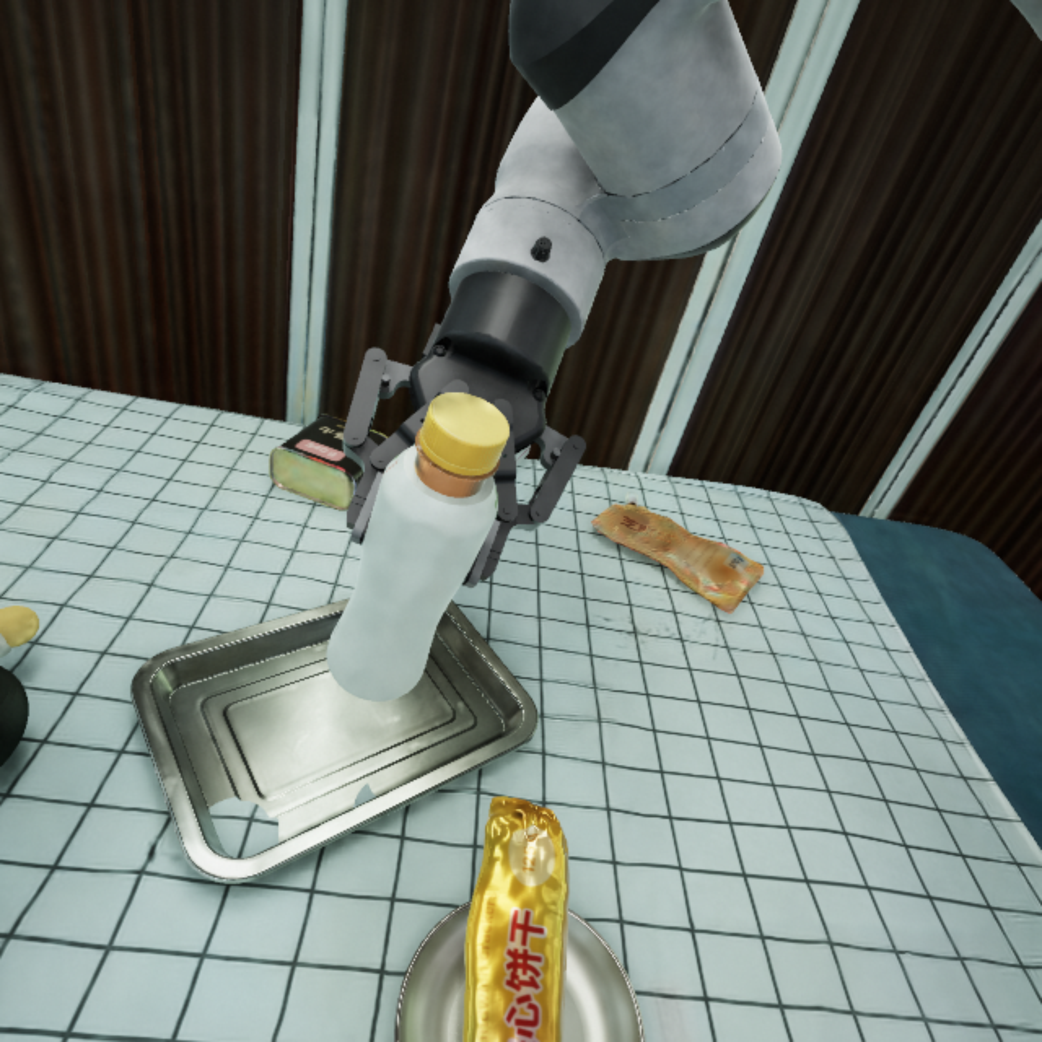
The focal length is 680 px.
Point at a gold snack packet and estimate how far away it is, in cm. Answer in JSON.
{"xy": [513, 961], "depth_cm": 32.7}
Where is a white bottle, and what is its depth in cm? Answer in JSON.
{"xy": [393, 650], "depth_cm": 39.2}
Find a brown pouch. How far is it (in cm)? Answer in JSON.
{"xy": [725, 570], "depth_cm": 72.2}
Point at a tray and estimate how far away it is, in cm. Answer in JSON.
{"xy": [284, 749], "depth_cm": 45.1}
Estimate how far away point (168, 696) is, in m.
0.463
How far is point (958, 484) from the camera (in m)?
1.045
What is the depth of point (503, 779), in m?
0.472
